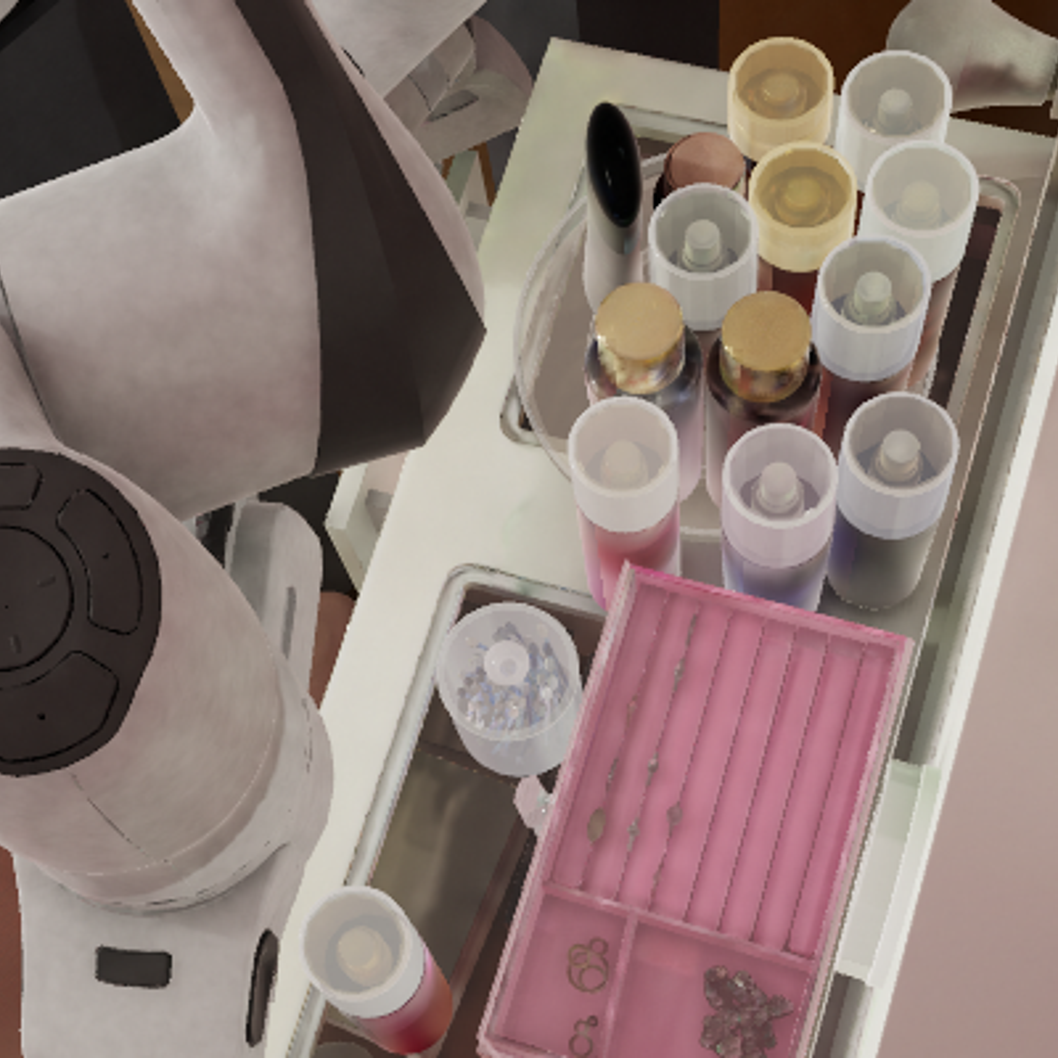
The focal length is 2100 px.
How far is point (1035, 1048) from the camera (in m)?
0.362
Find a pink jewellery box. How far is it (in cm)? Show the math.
Pixel: (651, 815)
Edge pixels: (515, 798), (848, 886)
Apparent size = sqrt((848 - 515)^2 + (886 - 798)^2) = 344 px
Real size: about 15.4 cm
Distance from the camera = focal length * real size / apparent size = 2100 * 15.4 / 344 = 94.0 cm
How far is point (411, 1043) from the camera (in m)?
1.001
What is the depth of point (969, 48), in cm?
100.6
